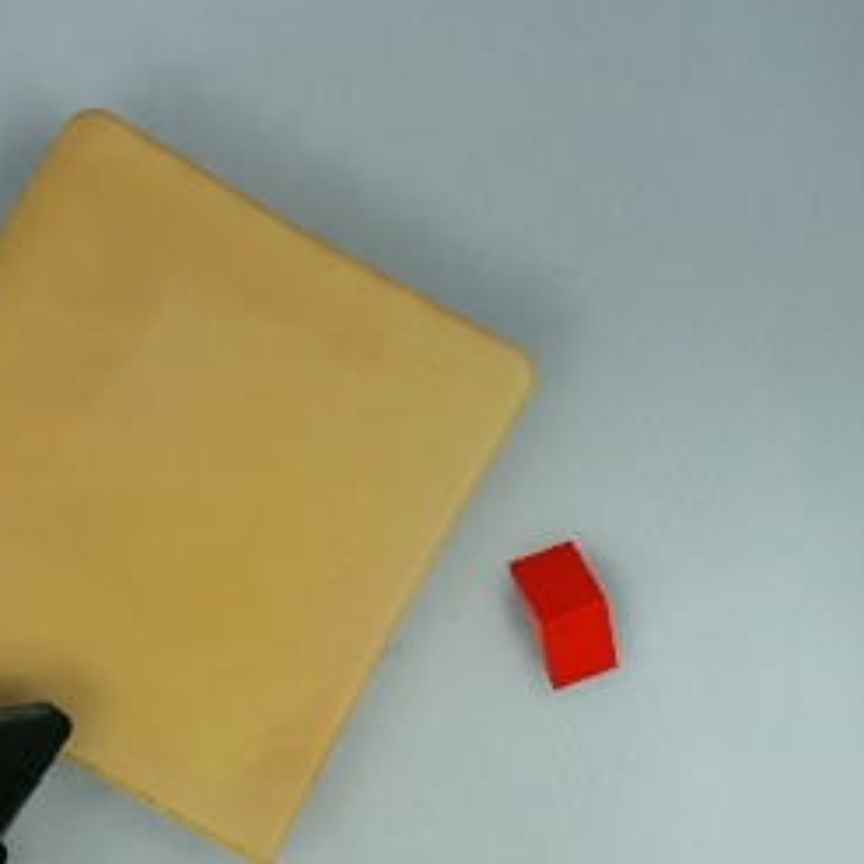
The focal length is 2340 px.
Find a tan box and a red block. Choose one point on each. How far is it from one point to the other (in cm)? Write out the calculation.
Tan box: pixel (166, 459), depth ≈ 76.0 cm
Red block: pixel (561, 620), depth ≈ 81.4 cm
Gap across the image ≈ 14.1 cm
Depth gap = 81.4 − 76.0 = 5.4 cm
Straight-line distance = √(gap across the image² + depth gap²) = √(14.1² + 5.4²) = 15.1 cm
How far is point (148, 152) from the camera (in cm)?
77.2
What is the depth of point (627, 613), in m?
0.842
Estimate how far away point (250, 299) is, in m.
0.771
